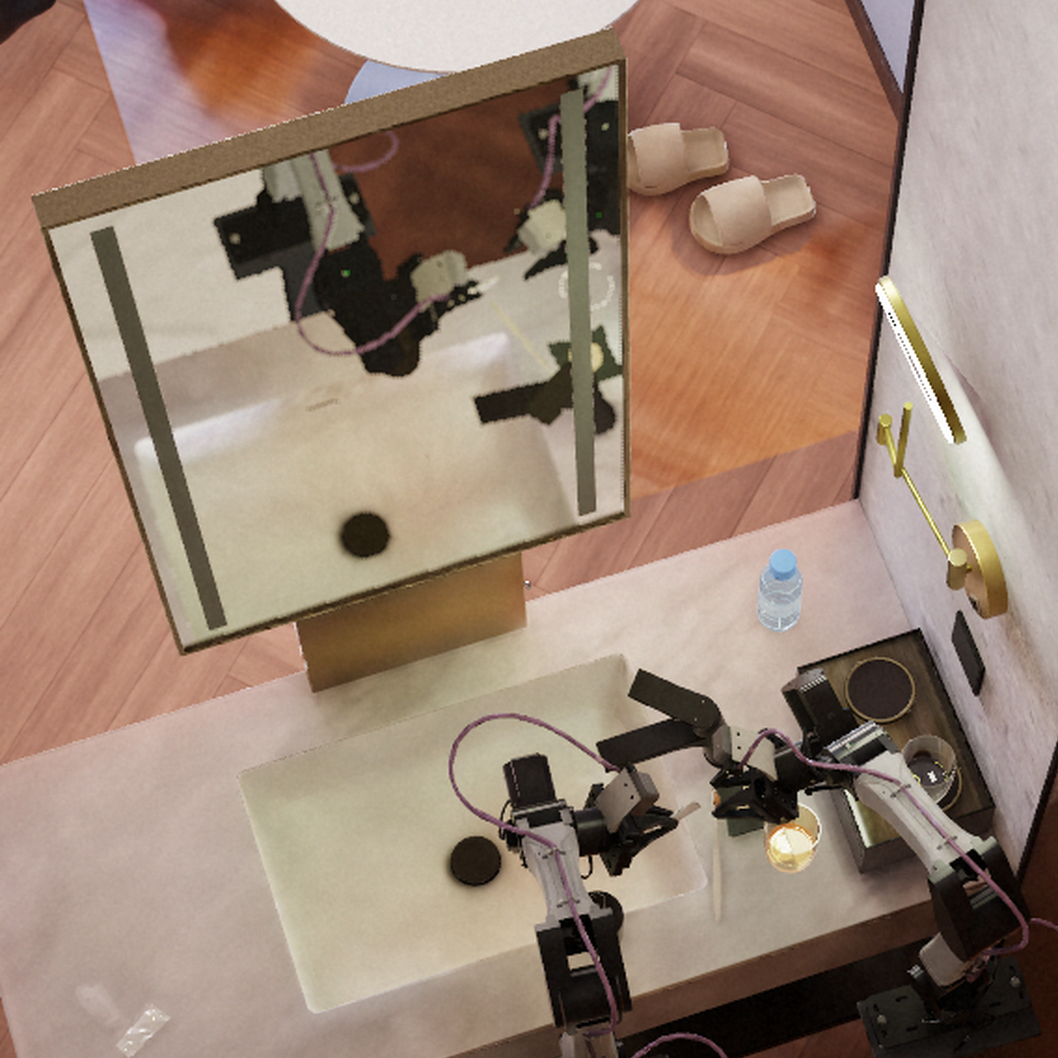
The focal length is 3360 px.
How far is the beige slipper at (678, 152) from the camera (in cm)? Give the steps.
Actual size ~ 10.1 cm
Edges: (678, 125), (678, 185)
Size in the image = 185 - 125 = 60 px
Depth = focal length * actual size / size in the image = 3360 * 10.1 / 60 = 565.6 cm
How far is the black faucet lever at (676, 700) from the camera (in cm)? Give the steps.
Actual size ~ 12.2 cm
Edges: (633, 679), (718, 722)
Size in the image = sqrt((718 - 633)**2 + (722 - 679)**2) = 95 px
Depth = focal length * actual size / size in the image = 3360 * 12.2 / 95 = 431.5 cm
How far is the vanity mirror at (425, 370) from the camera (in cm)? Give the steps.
Actual size ~ 59.9 cm
Edges: (115, 461), (629, 311)
Size in the image = sqrt((629 - 115)**2 + (461 - 311)**2) = 535 px
Depth = focal length * actual size / size in the image = 3360 * 59.9 / 535 = 376.2 cm
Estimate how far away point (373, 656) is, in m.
4.40
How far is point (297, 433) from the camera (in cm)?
379.0
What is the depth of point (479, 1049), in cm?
425.0
